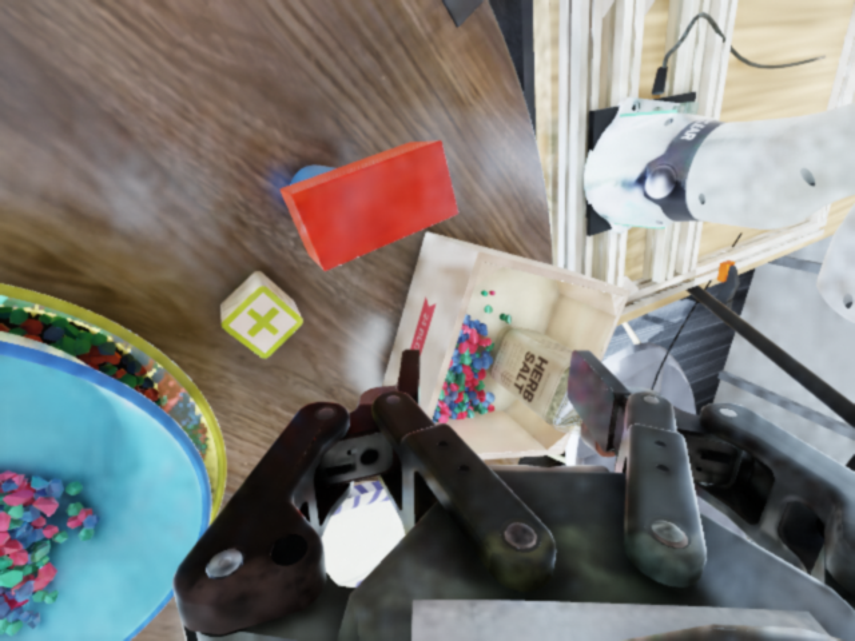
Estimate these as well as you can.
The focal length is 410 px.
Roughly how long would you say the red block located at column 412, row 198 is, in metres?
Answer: 0.062 meters
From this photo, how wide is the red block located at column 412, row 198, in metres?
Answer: 0.035 meters
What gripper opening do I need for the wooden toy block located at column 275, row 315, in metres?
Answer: 0.038 meters
